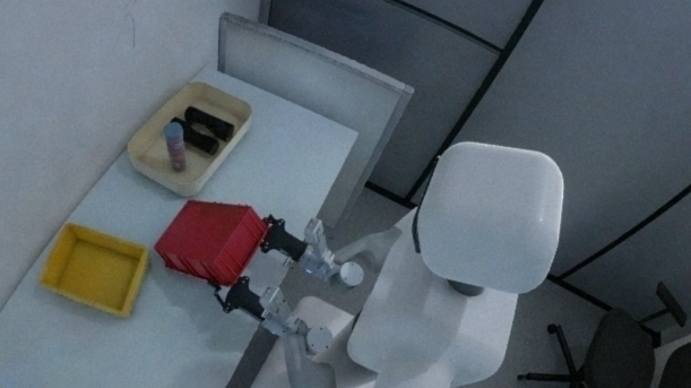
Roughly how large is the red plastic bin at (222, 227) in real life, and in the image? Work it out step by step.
Actual size ≈ 19.6 cm
Opposite edges: (187, 274), (234, 204)
Size in pixels = √((234 − 187)² + (274 − 204)²) = 84 px
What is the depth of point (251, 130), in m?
1.221
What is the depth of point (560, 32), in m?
1.050
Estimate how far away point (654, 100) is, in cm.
100.9
